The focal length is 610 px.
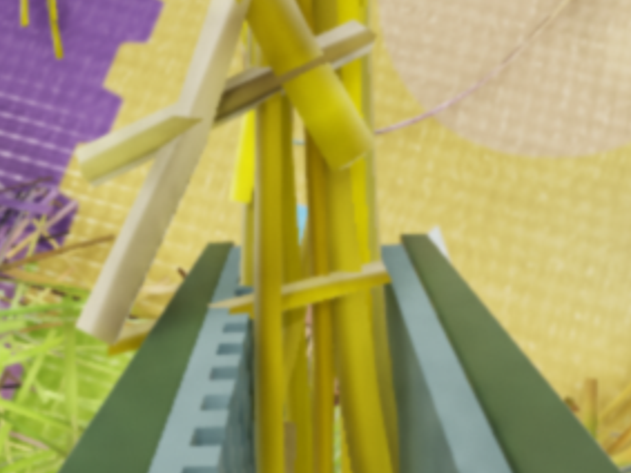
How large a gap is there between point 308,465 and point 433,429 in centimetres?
2.1

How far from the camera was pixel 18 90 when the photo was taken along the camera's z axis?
31.4 centimetres

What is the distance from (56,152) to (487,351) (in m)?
0.296

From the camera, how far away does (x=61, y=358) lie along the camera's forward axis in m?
0.271

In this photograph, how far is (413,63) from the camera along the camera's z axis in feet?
1.040

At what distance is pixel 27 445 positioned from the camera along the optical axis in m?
0.259

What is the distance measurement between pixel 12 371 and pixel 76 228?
7.1 centimetres

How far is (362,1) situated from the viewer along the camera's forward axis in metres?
0.065

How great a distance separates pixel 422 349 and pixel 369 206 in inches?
0.76

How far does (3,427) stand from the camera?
0.247m

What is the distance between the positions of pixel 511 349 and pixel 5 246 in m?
0.270

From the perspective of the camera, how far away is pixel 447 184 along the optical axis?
29.6 centimetres

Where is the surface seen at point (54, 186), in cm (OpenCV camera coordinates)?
(-12.7, -2.4, 29.8)

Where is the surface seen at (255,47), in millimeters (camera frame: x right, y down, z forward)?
(-6, -18, 61)

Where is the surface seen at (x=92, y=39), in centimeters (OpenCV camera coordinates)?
(-11.6, -10.1, 32.3)

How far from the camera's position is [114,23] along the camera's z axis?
1.070 feet

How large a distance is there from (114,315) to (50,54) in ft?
1.023

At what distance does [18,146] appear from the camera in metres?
0.304
